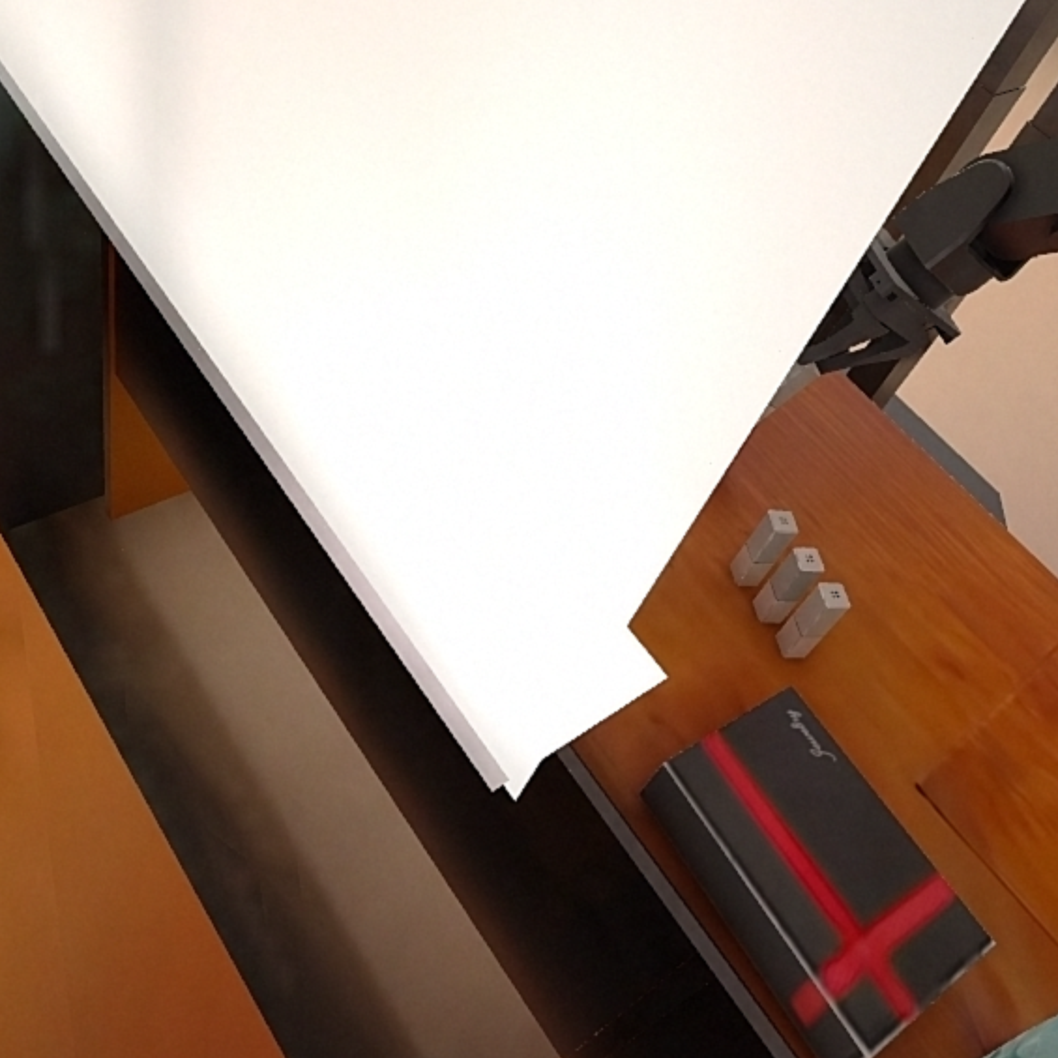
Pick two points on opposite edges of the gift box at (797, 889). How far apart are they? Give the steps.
Physical size ≈ 13.8 cm
Endpoints: (733, 934), (898, 821)
Apparent size = √((898 - 733)² + (934 - 821)²) = 200 px
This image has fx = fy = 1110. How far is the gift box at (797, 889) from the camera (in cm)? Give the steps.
Depth = focal length × physical size / apparent size = 1110 × 13.8 / 200 = 76.6 cm
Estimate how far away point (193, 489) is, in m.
1.327
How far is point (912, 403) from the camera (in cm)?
234.5
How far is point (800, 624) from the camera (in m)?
0.863
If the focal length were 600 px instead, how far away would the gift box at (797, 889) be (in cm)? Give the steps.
Depth = focal length × physical size / apparent size = 600 × 13.8 / 200 = 41.4 cm
